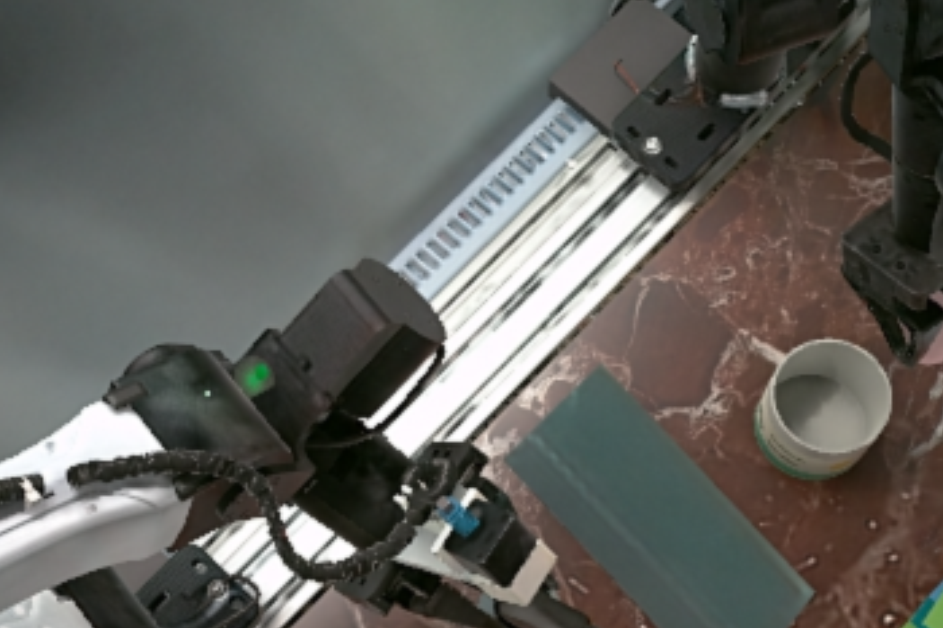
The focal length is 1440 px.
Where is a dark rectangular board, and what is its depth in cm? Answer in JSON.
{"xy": [680, 543], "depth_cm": 97.0}
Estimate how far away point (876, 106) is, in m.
1.052
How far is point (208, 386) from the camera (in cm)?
67.7
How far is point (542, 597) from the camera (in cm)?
77.0
